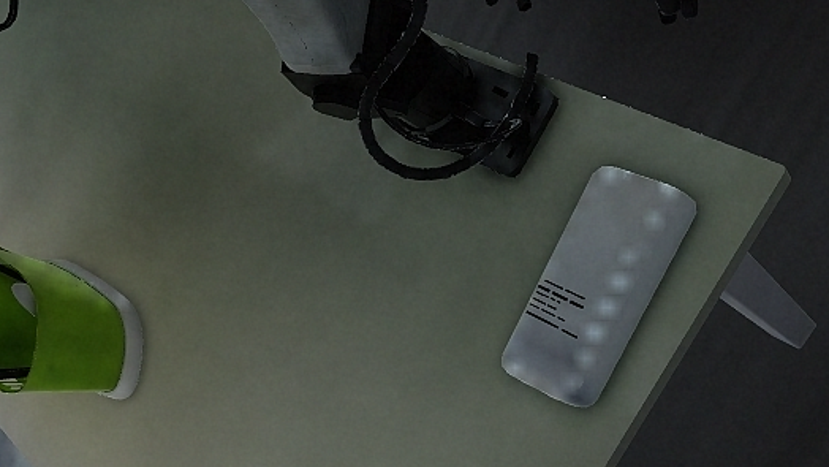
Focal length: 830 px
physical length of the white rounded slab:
15.9cm
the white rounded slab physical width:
7.3cm
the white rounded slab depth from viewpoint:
55.8cm
